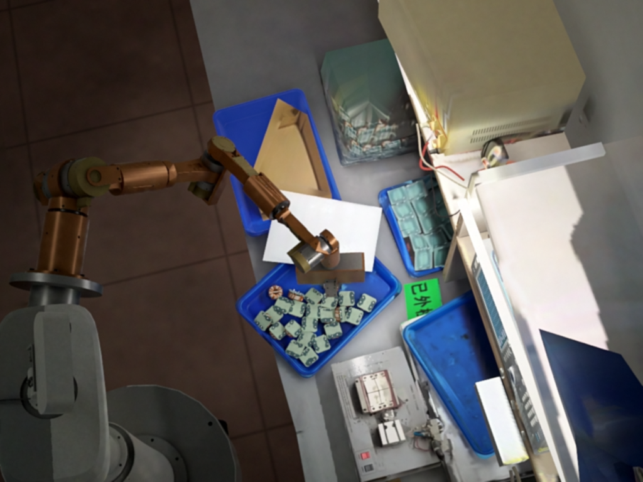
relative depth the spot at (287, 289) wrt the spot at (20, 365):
0.7 metres
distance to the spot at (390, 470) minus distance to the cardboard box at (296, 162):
-0.3 metres
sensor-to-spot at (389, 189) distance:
2.3 metres
